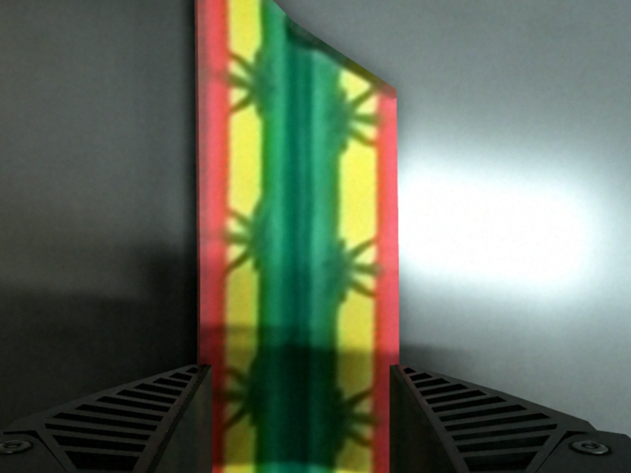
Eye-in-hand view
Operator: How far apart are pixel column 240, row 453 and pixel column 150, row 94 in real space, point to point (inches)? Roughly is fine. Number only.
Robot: 3
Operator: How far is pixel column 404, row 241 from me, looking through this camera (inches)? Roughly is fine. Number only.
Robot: 7
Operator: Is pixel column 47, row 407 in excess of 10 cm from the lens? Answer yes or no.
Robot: yes
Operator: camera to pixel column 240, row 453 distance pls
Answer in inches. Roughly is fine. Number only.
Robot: 6
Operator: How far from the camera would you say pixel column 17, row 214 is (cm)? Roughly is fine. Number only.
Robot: 16
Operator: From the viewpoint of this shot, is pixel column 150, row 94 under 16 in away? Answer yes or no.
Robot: yes
